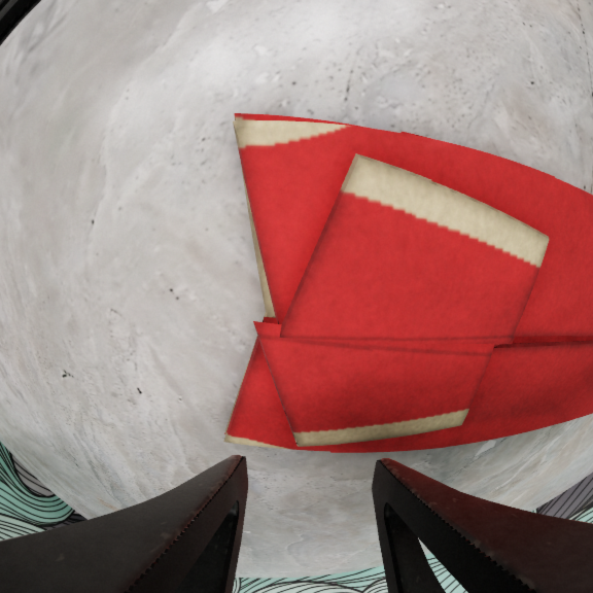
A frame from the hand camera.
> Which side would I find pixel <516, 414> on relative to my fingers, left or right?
Pixel <516, 414>? right.
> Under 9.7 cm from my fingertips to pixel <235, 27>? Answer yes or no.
no
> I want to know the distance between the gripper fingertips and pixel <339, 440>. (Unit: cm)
Something like 8.1 cm.
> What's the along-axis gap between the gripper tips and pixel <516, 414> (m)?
Something like 0.073 m.
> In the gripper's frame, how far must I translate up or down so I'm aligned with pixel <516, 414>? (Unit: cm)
The up/down offset of pixel <516, 414> from the tool axis, in the gripper frame, is 3.7 cm down.
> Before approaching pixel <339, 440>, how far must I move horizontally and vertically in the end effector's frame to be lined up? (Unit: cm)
Move 1.9 cm to the right and 3.5 cm down.
